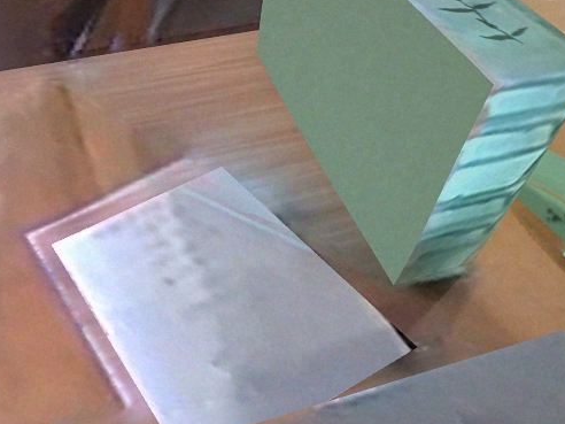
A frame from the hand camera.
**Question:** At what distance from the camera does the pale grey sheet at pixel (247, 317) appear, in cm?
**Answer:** 36.2

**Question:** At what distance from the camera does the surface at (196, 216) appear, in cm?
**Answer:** 40.6

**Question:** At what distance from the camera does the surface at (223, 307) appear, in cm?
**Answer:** 36.4

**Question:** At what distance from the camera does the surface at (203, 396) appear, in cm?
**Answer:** 32.6

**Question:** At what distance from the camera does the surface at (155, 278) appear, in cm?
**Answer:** 36.9

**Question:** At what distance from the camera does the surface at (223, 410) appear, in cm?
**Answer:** 32.3

